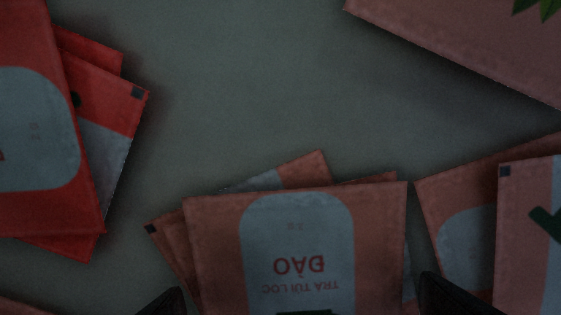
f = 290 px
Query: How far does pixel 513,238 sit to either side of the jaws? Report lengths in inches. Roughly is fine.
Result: right by 3 in
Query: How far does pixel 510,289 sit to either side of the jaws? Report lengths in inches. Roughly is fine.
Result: right by 3 in
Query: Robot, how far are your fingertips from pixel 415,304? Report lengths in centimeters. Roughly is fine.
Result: 4 cm
